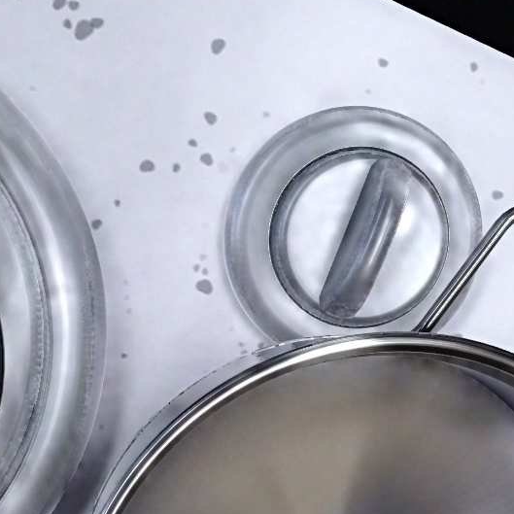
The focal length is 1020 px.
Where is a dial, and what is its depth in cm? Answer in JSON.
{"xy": [371, 249], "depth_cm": 19.3}
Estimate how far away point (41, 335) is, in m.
0.207
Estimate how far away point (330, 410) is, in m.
0.174
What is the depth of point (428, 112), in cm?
21.2
